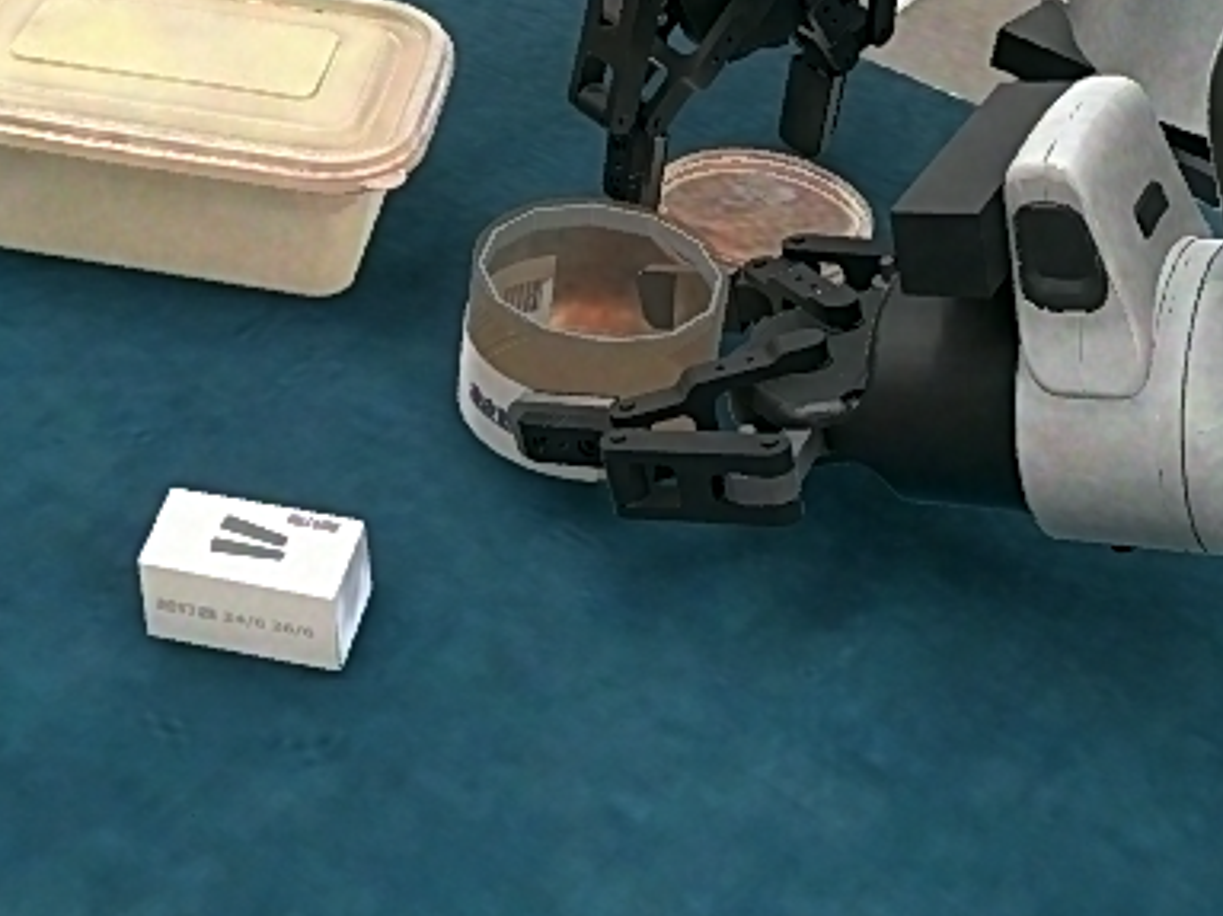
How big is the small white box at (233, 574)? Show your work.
Actual size ≈ 6.7 cm
Endpoints: (140, 558), (367, 599)
Apparent size = √((367 - 140)² + (599 - 558)²) = 231 px
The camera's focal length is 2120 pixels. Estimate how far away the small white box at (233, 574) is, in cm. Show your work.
Depth = focal length × actual size / apparent size = 2120 × 6.7 / 231 = 61.5 cm
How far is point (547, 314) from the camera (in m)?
0.743
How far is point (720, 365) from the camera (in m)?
0.641
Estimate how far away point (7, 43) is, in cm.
74.2
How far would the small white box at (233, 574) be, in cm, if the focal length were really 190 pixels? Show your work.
Depth = focal length × actual size / apparent size = 190 × 6.7 / 231 = 5.5 cm
